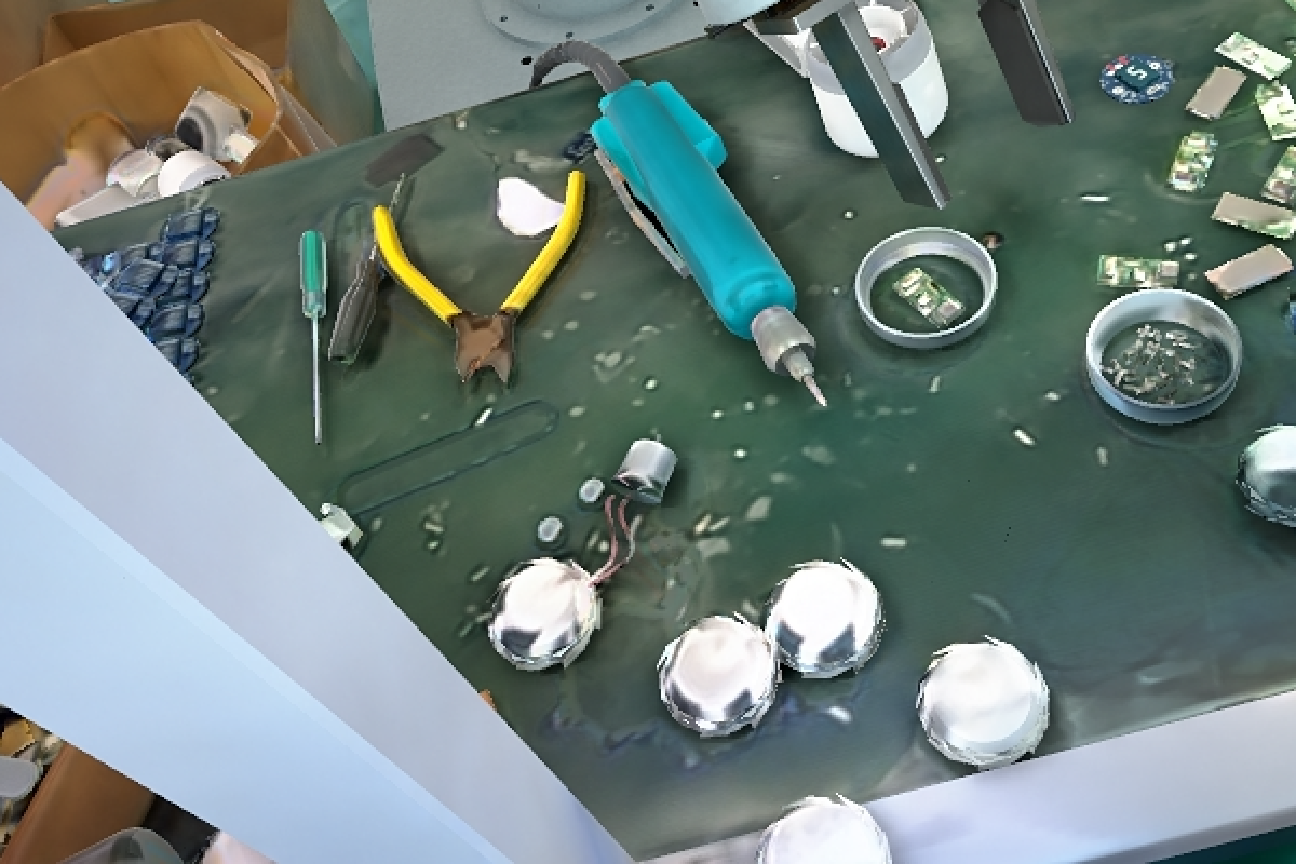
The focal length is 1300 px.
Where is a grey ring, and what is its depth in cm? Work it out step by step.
Position in the image: (929, 238)
Edges: (855, 288), (995, 288)
Span in the image = 995 - 855 = 140 px
Real span ≈ 5.9 cm
Depth = focal length · real span / span in the image = 1300 · 5.9 / 140 = 54.8 cm
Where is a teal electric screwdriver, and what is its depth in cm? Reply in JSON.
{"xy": [705, 212], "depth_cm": 56.8}
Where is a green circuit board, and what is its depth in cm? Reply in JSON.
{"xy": [932, 292], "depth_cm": 55.9}
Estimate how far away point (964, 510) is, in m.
0.50
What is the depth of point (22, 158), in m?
1.21
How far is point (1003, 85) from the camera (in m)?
0.63
